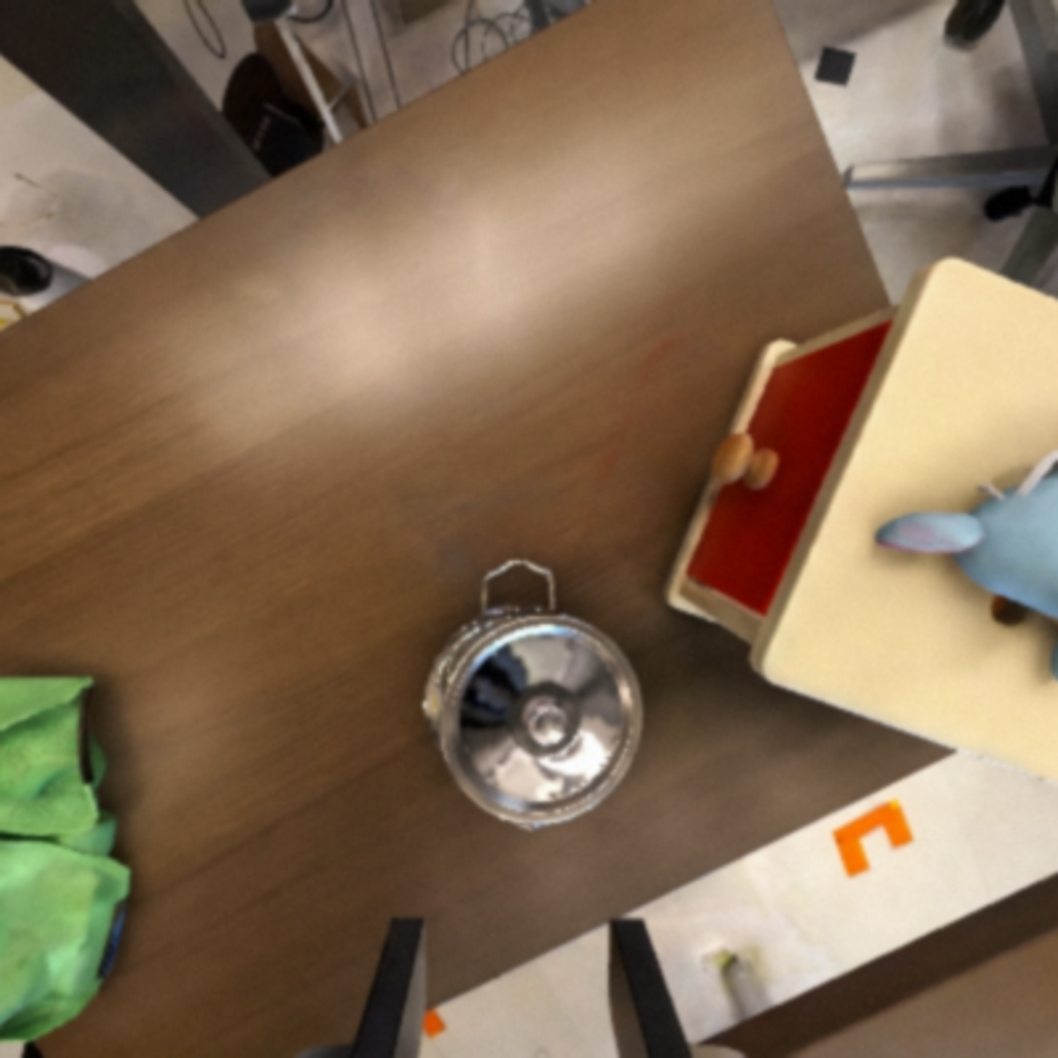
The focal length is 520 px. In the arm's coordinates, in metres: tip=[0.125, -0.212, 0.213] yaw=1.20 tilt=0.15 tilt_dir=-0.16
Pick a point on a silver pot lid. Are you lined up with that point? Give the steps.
Silver pot lid: at (530, 681)
Where the gripper would land: (504, 699)
Gap right in the image ≈ 0.012 m
Gap up in the image ≈ 0.008 m
Image right, in the arm's axes = (cos(yaw), sin(yaw)) = (cos(1.20), sin(1.20)) = (0.362, 0.932)
Image up, in the arm's axes = (-sin(yaw), cos(yaw)) = (-0.932, 0.362)
Move = gap right × image right + gap up × image up = 0.012 × (0.362, 0.932) + 0.008 × (-0.932, 0.362) = (-0.003, 0.014) m
Goal = tip + move = (0.125, -0.212) + (-0.003, 0.014) = (0.122, -0.198) m
Length of the move = √((-0.003)² + 0.014²) = 0.014 m
Lined up (within 0.02 m)? 0.014 < 0.02, so yes
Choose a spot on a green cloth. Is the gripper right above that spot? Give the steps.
Green cloth: at (35, 884)
Where the gripper would land: (504, 699)
Gap right in the image ≈ -0.245 m
Gap up in the image ≈ -0.108 m
Image right, in the arm's axes = (cos(yaw), sin(yaw)) = (cos(1.20), sin(1.20)) = (0.362, 0.932)
Image up, in the arm's axes = (-sin(yaw), cos(yaw)) = (-0.932, 0.362)
Move = gap right × image right + gap up × image up = -0.245 × (0.362, 0.932) + (-0.108) × (-0.932, 0.362) = (0.012, -0.267) m
Goal = tip + move = (0.125, -0.212) + (0.012, -0.267) = (0.137, -0.479) m
Length of the move = √(0.012² + (-0.267)²) = 0.267 m
Lined up (within 0.02 m)? 0.267 ≥ 0.02, so no
